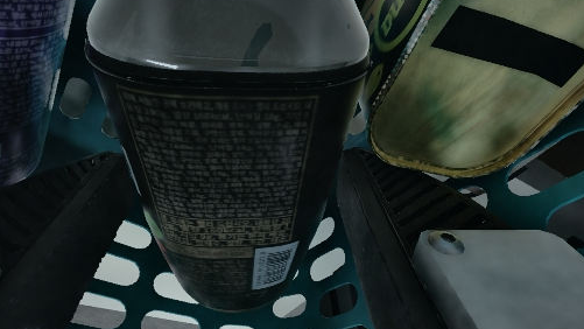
[request] Is pixel (227, 323) located more distant from the camera compared to the coffee bottle at (201, 98)? Answer yes or no.
[reply] Yes
[request] Along the optical axis, what's the offset from pixel (285, 121) to pixel (156, 231) in meters?
[reply] 0.030
[request] From the camera's point of view, is pixel (414, 265) or pixel (121, 294) farther away?
[reply] pixel (121, 294)
[request] Which one is deeper in the image, pixel (532, 142) or pixel (336, 116)?
[reply] pixel (532, 142)
